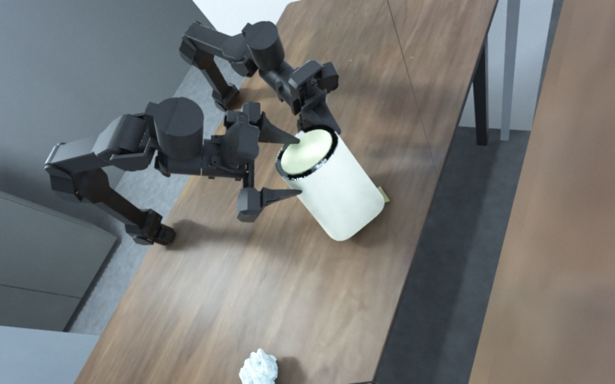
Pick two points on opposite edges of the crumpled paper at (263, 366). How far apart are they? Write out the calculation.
Real size ≈ 6.3 cm
Edge pixels: (243, 366), (277, 366)
Size in pixels = 277 - 243 = 34 px
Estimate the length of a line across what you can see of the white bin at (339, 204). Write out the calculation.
Real size ≈ 11.6 cm
Edge pixels: (302, 202), (355, 159)
Size in pixels = √((355 - 302)² + (202 - 159)²) = 68 px
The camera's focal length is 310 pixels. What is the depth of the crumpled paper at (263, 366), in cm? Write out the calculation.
Distance = focal length × real size / size in pixels = 310 × 6.3 / 34 = 57.4 cm
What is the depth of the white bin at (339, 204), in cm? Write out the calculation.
Distance = focal length × real size / size in pixels = 310 × 11.6 / 68 = 52.9 cm
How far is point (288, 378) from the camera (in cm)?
58.7
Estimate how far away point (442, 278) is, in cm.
121.8
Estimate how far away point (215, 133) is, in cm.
104.6
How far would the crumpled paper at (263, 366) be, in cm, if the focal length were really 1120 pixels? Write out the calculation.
Distance = focal length × real size / size in pixels = 1120 × 6.3 / 34 = 207.5 cm
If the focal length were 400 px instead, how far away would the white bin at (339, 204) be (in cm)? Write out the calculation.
Distance = focal length × real size / size in pixels = 400 × 11.6 / 68 = 68.2 cm
